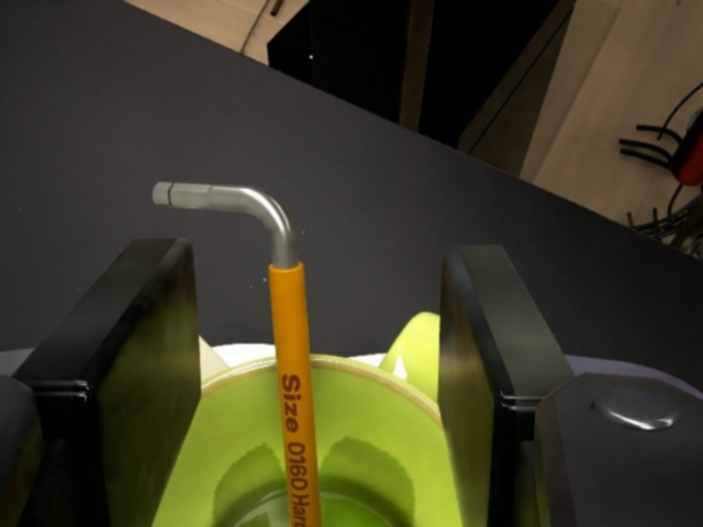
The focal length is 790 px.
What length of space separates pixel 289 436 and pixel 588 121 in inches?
53.71

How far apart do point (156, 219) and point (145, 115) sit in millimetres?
70

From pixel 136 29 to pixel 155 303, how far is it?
1.413 feet

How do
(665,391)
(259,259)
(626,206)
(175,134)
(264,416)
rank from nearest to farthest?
(665,391) → (264,416) → (259,259) → (175,134) → (626,206)

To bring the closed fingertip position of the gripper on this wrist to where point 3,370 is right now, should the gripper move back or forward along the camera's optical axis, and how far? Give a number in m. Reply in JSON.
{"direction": "back", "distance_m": 0.031}

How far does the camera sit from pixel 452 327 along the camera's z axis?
8.2cm

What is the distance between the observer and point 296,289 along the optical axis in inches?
6.62

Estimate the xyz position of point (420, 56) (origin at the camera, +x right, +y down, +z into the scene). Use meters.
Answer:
(0.051, -0.155, 0.592)

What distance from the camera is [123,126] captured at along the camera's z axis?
0.427 m

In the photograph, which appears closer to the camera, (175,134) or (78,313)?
(78,313)

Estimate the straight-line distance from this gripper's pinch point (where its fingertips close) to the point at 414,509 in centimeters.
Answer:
15.5

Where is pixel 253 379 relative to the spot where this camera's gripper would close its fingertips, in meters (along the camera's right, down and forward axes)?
(-0.019, 0.020, 0.088)

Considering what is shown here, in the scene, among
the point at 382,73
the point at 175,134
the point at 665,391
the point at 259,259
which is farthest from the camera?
the point at 382,73

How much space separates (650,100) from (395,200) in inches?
47.86

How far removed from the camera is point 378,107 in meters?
0.619

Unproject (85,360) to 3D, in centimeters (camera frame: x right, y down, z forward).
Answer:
(-2.0, 0.7, 6.0)

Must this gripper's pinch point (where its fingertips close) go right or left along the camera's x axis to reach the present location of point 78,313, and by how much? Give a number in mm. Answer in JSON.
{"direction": "left", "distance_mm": 20}

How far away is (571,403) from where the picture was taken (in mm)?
50

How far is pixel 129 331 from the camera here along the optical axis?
2.61 inches

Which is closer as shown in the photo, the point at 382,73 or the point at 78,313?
the point at 78,313

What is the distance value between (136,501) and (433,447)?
12.7 centimetres

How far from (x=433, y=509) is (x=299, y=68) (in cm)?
71.7

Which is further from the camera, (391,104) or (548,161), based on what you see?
(548,161)

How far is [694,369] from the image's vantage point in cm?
35.8

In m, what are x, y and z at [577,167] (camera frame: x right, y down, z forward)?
(0.394, -0.168, 1.380)

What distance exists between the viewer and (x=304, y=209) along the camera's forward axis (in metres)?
0.401

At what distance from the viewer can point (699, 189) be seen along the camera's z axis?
1.359 metres
